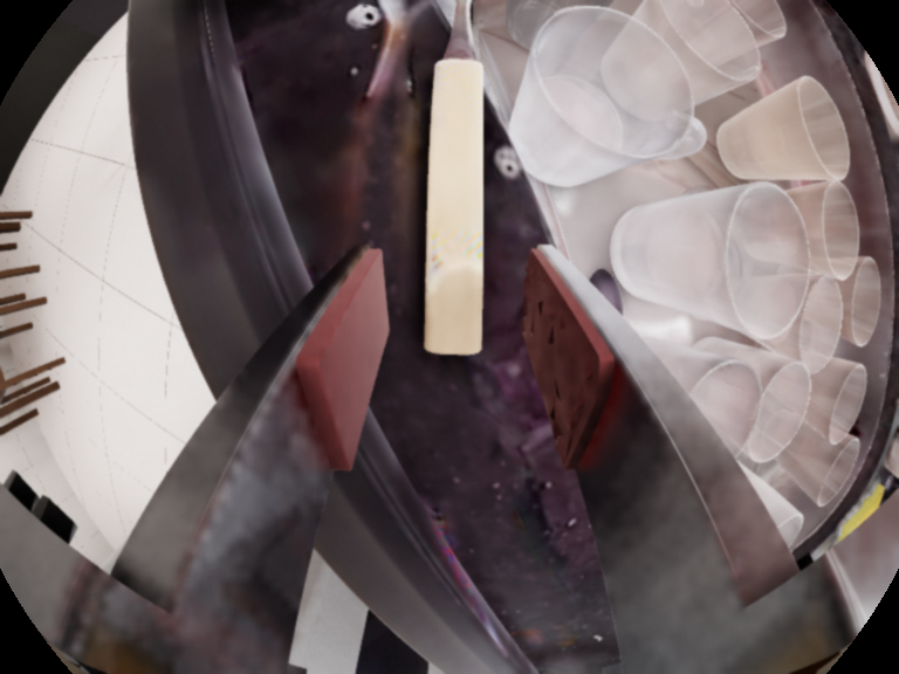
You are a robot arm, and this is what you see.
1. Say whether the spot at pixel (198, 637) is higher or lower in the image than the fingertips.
The spot at pixel (198, 637) is lower in the image.
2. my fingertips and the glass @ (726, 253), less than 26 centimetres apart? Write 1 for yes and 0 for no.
1
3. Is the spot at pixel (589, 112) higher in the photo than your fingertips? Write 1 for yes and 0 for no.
1.
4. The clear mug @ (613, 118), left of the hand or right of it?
Relative to the gripper, the clear mug @ (613, 118) is on the right.
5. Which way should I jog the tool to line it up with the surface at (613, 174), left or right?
The surface at (613, 174) is positioned to the gripper's right.
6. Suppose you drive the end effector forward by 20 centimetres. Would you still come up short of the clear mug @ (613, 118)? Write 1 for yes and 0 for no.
0
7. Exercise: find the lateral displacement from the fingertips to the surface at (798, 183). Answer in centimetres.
The side offset from the fingertips to the surface at (798, 183) works out to 33.5 centimetres right.
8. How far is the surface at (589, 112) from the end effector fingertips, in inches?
Measured from the fingertips, the surface at (589, 112) is 6.6 inches away.
